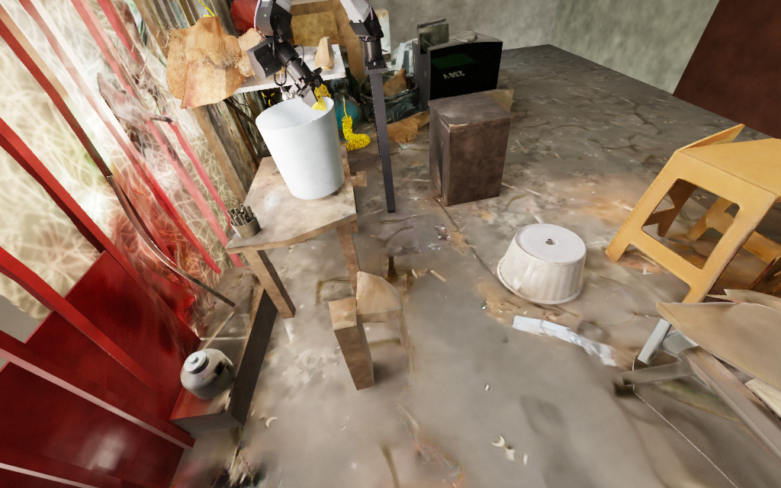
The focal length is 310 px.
What's the actual width of the dark brown rectangular block at (454, 159)?
[a] 18.9 cm [b] 40.3 cm
Answer: b
Would you say the yellow coiled air hose at (345, 123) or the orange plastic stool at (756, 169) is farther from the camera?
[a] the orange plastic stool [b] the yellow coiled air hose
Answer: b
Give the depth of the dark brown rectangular block at (454, 159) relative to the camera.
[a] 139.6 cm [b] 205.8 cm
Answer: a
What's the as-the-crow-flies distance from the dark brown rectangular block at (454, 159) to the cream upturned ribbed plant pot at (552, 271)?
[a] 141.6 cm [b] 66.3 cm [c] 302.2 cm
Answer: b
How far away from the viewer does the cream upturned ribbed plant pot sit?
[a] 613.0 cm [b] 333.6 cm [c] 181.6 cm [d] 98.8 cm
Answer: d
